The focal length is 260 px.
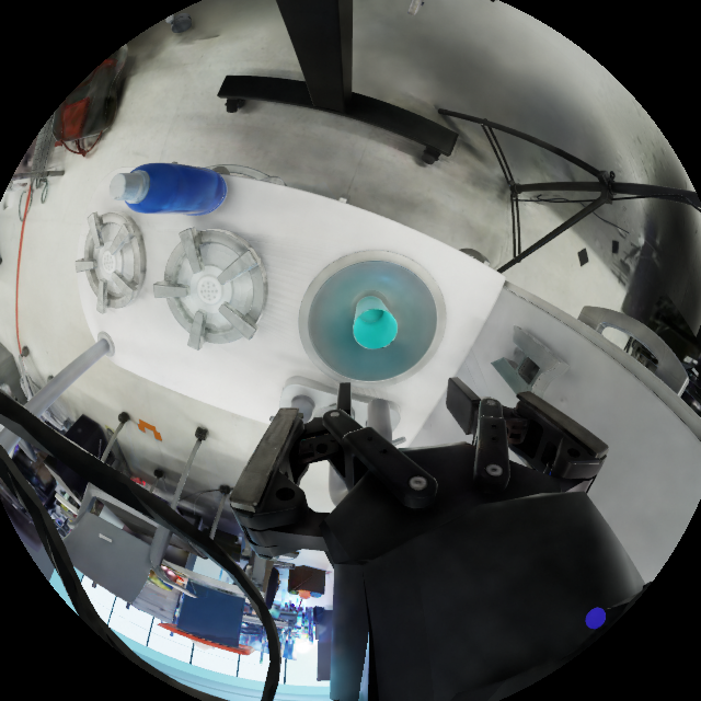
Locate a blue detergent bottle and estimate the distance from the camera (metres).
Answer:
(167,180), 0.128 metres

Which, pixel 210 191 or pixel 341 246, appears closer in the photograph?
pixel 210 191

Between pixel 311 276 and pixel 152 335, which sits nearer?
pixel 311 276

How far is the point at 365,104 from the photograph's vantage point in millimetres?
414

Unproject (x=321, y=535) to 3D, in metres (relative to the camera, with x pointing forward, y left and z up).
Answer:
(0.064, 0.009, -0.054)

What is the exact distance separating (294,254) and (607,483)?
321mm

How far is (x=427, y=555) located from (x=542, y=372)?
0.608ft

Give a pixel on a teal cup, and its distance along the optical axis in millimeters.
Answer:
[374, 322], 345 millimeters

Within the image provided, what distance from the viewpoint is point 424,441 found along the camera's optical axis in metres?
0.339

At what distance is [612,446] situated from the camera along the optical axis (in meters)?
0.096

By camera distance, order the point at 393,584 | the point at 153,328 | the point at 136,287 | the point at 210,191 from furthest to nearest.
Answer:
the point at 153,328 → the point at 136,287 → the point at 210,191 → the point at 393,584

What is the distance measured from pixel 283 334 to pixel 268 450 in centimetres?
21.6

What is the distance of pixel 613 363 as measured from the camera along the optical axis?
11.2 cm

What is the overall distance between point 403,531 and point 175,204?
24.0cm

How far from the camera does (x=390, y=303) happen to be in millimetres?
336

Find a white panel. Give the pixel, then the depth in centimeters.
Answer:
(590, 321), 16.1 centimeters

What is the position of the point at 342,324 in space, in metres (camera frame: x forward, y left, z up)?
(0.342, 0.011, 0.034)

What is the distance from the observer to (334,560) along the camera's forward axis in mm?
55

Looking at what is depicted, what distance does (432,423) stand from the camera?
0.337 meters

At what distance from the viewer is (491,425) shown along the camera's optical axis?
0.304 feet
